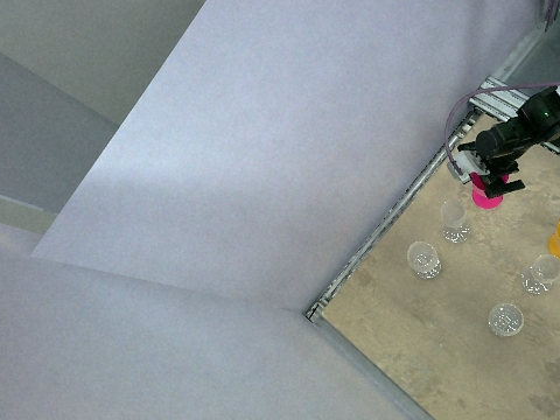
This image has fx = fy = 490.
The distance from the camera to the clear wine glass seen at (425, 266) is 1.102 m.
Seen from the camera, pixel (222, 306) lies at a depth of 0.882 m.
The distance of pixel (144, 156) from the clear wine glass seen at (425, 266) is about 0.734 m.
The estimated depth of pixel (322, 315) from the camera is 1.334 m.
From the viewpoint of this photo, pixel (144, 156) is 0.587 m away.
